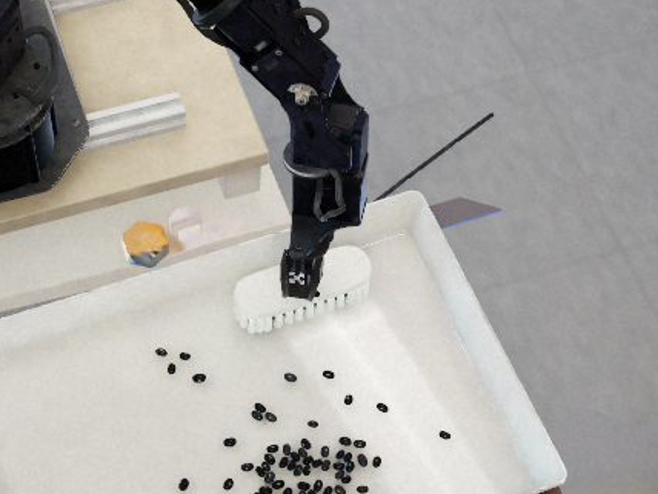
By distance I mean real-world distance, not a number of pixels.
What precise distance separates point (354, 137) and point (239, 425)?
0.774 ft

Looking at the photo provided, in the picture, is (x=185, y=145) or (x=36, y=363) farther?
(x=185, y=145)

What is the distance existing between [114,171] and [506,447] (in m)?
0.37

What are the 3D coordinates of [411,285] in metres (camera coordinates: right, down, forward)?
(0.061, 0.028, 1.240)

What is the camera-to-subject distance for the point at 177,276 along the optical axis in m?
1.21

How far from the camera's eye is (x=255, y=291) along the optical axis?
47.20 inches

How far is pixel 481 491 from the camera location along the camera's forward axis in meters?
1.15

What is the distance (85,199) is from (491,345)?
1.079ft

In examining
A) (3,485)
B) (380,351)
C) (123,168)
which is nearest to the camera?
(3,485)

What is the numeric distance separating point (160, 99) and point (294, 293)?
0.768 ft

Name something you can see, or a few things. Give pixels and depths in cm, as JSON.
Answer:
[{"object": "white tray", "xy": [96, 477], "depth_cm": 114.3}, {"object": "white brush", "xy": [266, 294], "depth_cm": 119.8}]

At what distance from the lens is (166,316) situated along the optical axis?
3.986 feet

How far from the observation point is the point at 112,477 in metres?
1.14

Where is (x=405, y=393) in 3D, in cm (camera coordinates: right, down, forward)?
(5.4, 10.4, 119.2)

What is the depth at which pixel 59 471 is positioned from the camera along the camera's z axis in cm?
114.4

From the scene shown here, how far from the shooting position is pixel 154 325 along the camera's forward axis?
1210 millimetres

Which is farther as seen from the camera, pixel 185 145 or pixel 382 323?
pixel 185 145

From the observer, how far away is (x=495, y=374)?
1187 mm
